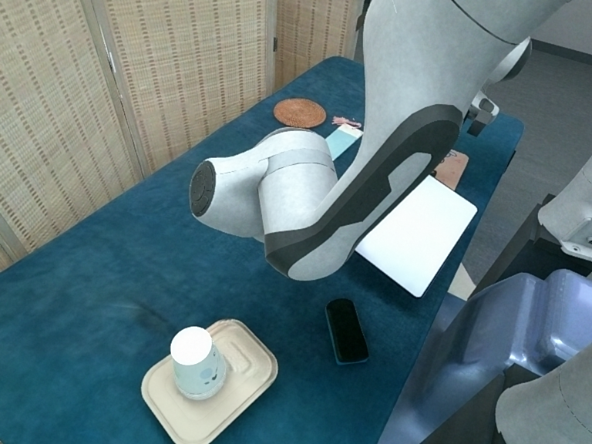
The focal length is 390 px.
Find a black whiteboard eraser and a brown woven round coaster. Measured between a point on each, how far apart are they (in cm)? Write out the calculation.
Black whiteboard eraser: at (342, 309), depth ≈ 69.0 cm
Brown woven round coaster: at (298, 116), depth ≈ 113.7 cm
Gap in the image plane ≈ 46.5 cm
Depth gap = 113.7 - 69.0 = 44.7 cm
Total distance = √(gap in the image plane² + depth gap²) = √(46.5² + 44.7²) = 64.5 cm
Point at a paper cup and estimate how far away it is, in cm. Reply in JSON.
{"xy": [194, 353], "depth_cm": 49.4}
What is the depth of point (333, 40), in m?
1.439
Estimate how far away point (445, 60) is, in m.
0.271
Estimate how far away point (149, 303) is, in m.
0.698
